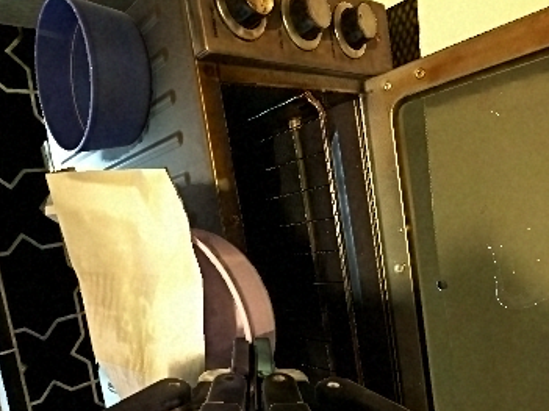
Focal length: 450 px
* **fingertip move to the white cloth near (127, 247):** Left 62 millimeters, up 45 millimeters, forward 32 millimeters.
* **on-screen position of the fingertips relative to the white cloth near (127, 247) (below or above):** Below.
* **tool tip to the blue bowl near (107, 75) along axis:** 133 millimeters.
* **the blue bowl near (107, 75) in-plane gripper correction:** Left 96 millimeters, up 140 millimeters.
